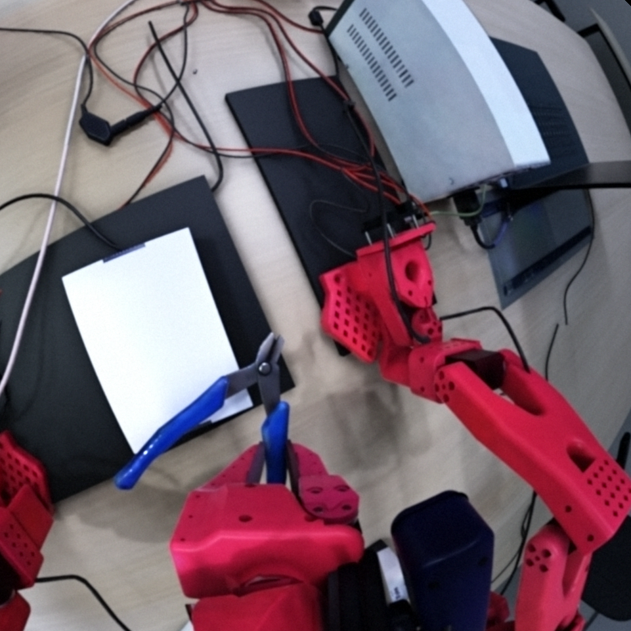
How far apart, point to point, are pixel (x=209, y=44) and the blue handled pliers @ (x=179, y=424)? Answer in inches. Just the number.
=> 13.3
How far does pixel (x=324, y=328) sit from the power supply @ (x=408, y=21)? Answer in inches. Just the number.
=> 11.0
The blue handled pliers @ (x=179, y=424) — depth? Answer in inches. Just the number.
=> 6.2
